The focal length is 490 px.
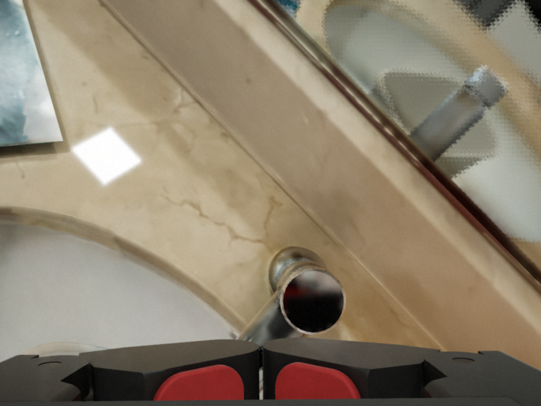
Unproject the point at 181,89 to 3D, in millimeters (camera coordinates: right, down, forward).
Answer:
(-79, -101, 437)

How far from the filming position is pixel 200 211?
38.5 centimetres

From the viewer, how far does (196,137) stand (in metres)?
0.42

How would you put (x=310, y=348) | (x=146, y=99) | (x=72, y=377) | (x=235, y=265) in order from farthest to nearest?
(x=146, y=99), (x=235, y=265), (x=310, y=348), (x=72, y=377)

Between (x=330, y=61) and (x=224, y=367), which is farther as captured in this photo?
(x=330, y=61)

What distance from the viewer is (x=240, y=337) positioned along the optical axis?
0.890 feet

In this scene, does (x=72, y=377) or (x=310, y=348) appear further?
(x=310, y=348)

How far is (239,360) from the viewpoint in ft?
0.50

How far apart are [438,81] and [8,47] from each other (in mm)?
309

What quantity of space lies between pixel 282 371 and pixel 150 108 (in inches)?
12.23

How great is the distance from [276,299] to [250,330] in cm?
2.3

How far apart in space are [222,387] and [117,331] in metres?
0.29

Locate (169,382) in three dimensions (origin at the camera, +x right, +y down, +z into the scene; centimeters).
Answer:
(-2.8, 4.9, 13.5)

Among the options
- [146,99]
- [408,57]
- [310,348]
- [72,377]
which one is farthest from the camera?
[146,99]

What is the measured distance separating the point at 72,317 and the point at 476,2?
14.58 inches

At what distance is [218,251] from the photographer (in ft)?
1.23

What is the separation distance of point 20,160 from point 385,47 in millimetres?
262

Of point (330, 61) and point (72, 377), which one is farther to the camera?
point (330, 61)

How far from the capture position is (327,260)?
1.371ft

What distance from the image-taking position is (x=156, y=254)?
0.35m

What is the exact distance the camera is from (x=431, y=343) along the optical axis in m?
0.42

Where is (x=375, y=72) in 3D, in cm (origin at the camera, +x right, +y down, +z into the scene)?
(7.4, -9.2, 34.4)

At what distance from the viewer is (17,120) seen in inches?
13.39
